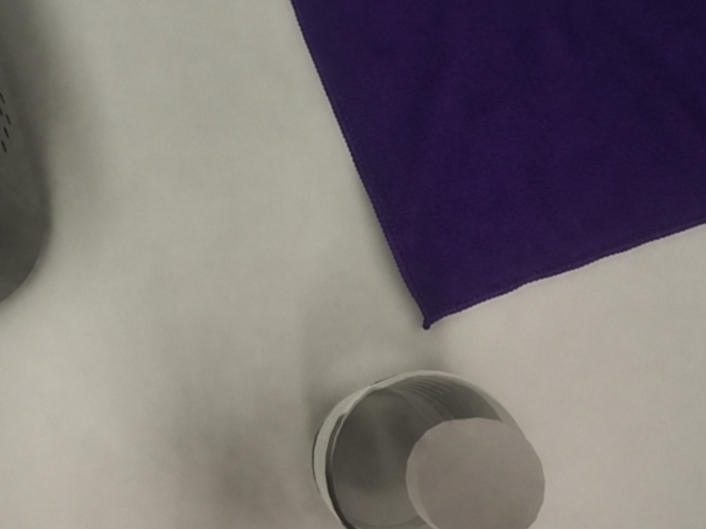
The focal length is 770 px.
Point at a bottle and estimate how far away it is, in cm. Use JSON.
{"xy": [471, 469], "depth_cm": 18.2}
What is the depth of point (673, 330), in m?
0.35
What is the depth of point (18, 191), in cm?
30.6
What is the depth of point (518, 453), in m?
0.18
